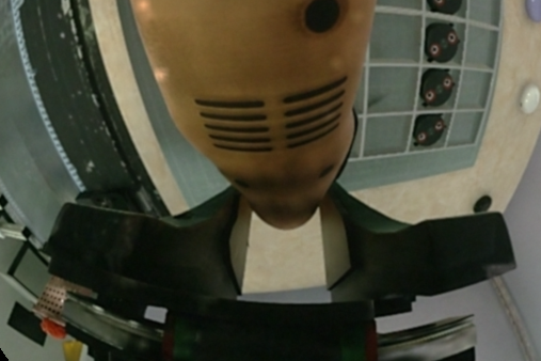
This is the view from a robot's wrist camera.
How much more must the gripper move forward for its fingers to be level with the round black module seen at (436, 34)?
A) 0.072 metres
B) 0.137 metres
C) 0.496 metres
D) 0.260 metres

B

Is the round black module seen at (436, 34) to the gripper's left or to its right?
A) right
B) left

A

